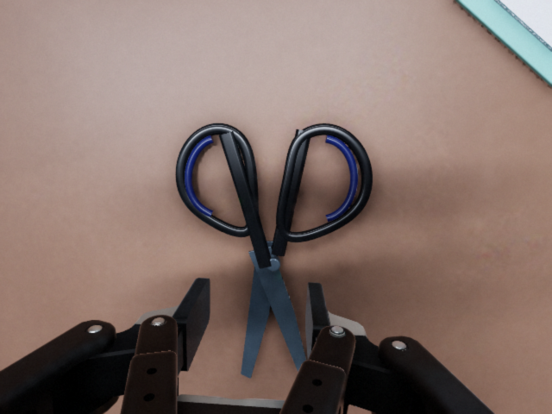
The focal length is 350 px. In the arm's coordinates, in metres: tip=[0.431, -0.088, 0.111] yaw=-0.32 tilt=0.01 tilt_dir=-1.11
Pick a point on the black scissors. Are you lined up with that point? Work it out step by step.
Black scissors: at (269, 291)
Going straight down, the gripper lands at: (264, 264)
Gap right in the picture ≈ 0.004 m
Gap up in the picture ≈ -0.019 m
Picture right, in the arm's axes = (cos(yaw), sin(yaw)) = (cos(-0.32), sin(-0.32)) = (0.949, -0.315)
Picture up, in the arm's axes = (-sin(yaw), cos(yaw)) = (0.315, 0.949)
Move = gap right × picture right + gap up × picture up = 0.004 × (0.949, -0.315) + (-0.019) × (0.315, 0.949) = (-0.002, -0.019) m
New position = tip + move = (0.431, -0.088) + (-0.002, -0.019) = (0.429, -0.107) m
Length of the move = √((-0.002)² + (-0.019)²) = 0.019 m
Lined up (within 0.02 m)? 0.019 < 0.02, so yes
